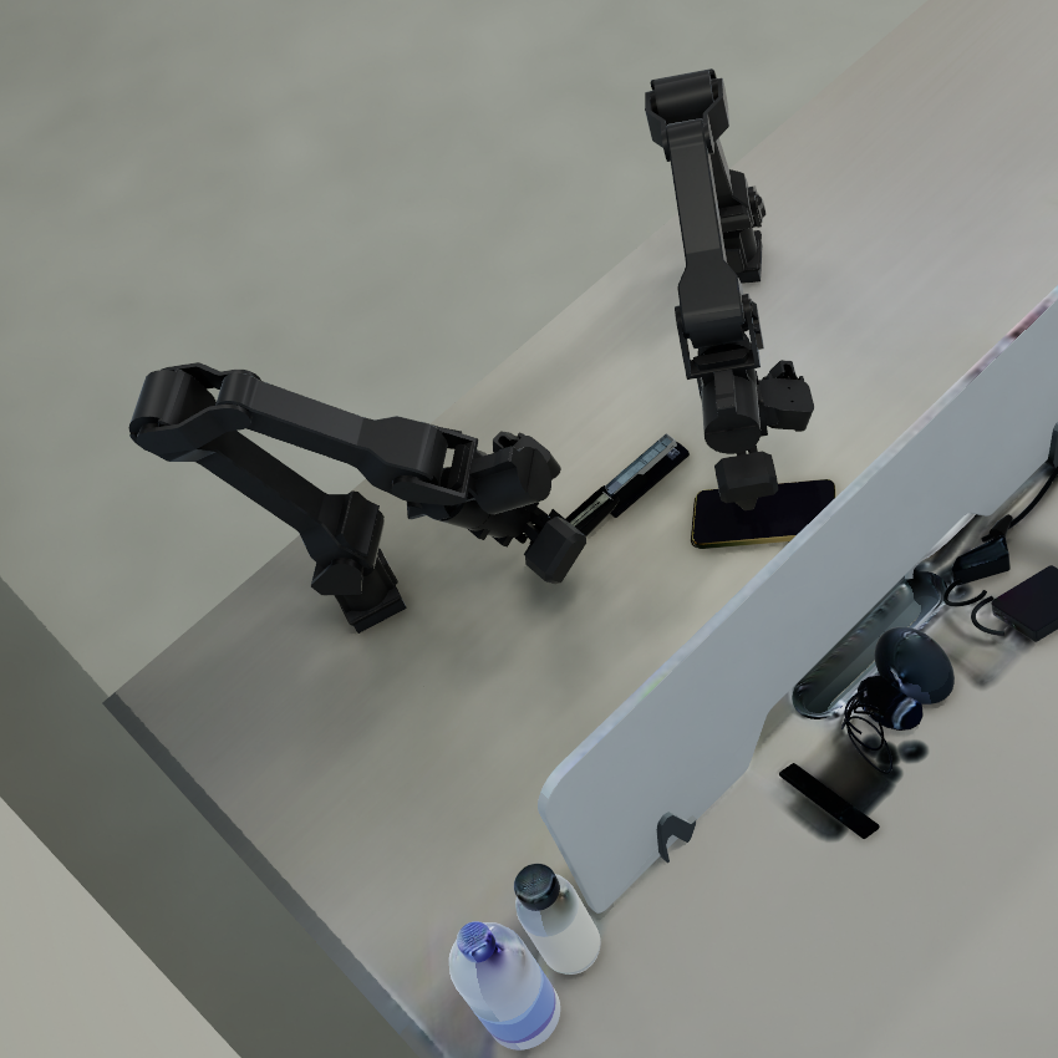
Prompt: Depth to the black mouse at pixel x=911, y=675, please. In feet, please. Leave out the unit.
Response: 6.3

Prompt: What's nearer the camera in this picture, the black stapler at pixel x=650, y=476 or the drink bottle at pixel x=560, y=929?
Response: drink bottle

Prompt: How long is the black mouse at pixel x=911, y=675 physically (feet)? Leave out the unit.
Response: 0.3

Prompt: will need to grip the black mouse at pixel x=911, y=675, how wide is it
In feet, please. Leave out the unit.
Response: 0.2

